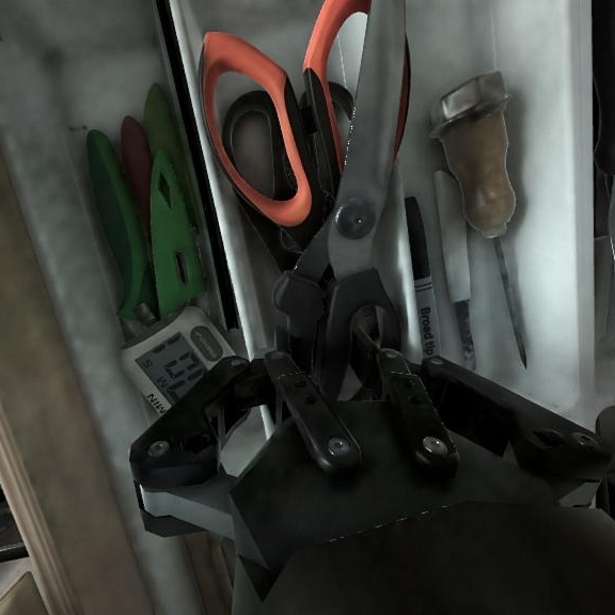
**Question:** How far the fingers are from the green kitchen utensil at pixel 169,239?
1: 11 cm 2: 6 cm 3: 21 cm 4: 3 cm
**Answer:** 1

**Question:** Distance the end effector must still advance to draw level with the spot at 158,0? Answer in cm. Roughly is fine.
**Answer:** 2 cm.

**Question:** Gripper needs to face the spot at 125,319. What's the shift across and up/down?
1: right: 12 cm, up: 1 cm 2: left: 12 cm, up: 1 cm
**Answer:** 2

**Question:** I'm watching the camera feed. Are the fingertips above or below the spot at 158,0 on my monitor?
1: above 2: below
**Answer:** 2

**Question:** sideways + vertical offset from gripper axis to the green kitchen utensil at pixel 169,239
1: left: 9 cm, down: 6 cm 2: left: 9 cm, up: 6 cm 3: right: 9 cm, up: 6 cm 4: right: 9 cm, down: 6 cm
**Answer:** 2

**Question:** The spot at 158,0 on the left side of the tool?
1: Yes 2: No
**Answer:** 1

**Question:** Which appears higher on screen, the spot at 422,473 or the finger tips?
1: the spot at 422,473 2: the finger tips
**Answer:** 2

